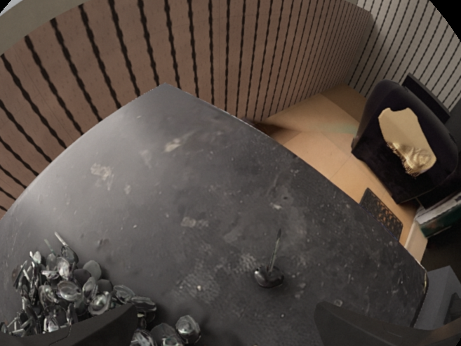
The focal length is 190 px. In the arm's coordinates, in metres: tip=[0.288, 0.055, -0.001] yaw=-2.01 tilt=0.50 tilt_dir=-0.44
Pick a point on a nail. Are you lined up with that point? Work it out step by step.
Nail: at (270, 273)
Going straight down, the gripper lands at: (223, 301)
Error right in the image ≈ 0.042 m
Error up in the image ≈ 0.025 m
Image right, in the arm's axes = (cos(yaw), sin(yaw)) = (cos(-2.01), sin(-2.01)) = (-0.425, -0.905)
Image up, in the arm's axes = (-sin(yaw), cos(yaw)) = (0.905, -0.425)
Move = error right × image right + error up × image up = 0.042 × (-0.425, -0.905) + 0.025 × (0.905, -0.425) = (0.005, -0.049) m
Target = tip + move = (0.288, 0.055) + (0.005, -0.049) = (0.293, 0.006) m
Distance to move = √(0.005² + (-0.049)²) = 0.049 m
Lined up (within 0.02 m)? 0.049 ≥ 0.02, so no
